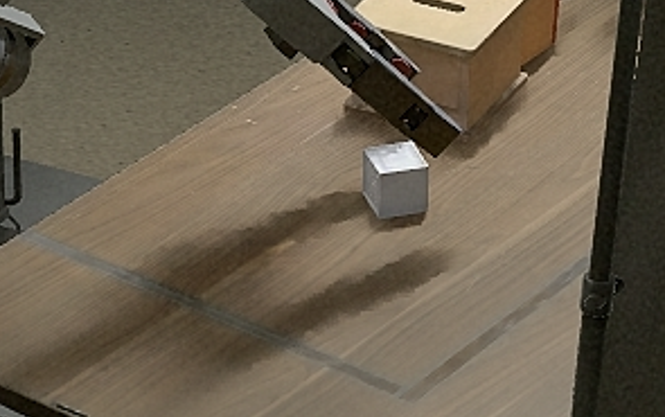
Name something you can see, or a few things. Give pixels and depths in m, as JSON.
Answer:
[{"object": "small white box", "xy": [393, 176], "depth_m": 4.434}]

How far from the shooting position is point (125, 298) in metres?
4.319

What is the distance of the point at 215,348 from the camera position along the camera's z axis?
4.244 m

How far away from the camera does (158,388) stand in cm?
418.3

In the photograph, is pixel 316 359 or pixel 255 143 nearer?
pixel 316 359

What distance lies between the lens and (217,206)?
4471 millimetres

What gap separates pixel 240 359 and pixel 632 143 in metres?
0.669

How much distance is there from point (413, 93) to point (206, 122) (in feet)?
1.194

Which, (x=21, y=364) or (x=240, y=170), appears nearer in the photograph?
(x=21, y=364)

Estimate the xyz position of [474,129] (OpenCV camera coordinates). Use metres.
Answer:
(0.148, -0.082, 4.590)

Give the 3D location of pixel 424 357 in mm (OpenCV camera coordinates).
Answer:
(89, 143, 4234)

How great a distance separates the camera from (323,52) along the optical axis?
13.971 ft

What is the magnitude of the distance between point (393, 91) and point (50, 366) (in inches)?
17.12

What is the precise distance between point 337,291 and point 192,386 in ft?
0.720

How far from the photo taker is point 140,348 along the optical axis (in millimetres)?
4243

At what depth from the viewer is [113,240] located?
4.413 meters

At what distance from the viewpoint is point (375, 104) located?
431.4 centimetres
